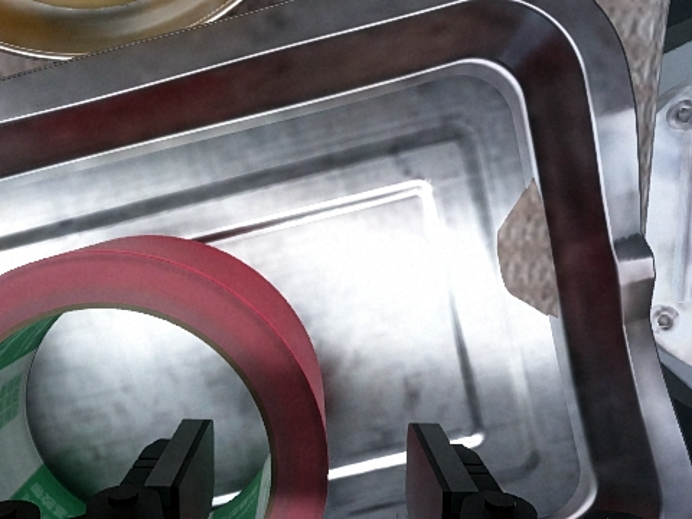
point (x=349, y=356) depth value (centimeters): 18.8
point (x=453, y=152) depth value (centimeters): 18.2
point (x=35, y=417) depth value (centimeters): 18.4
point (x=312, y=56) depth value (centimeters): 16.7
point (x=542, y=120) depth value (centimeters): 17.9
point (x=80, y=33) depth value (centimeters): 16.7
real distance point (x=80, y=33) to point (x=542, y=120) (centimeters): 12.9
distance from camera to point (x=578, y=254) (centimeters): 18.1
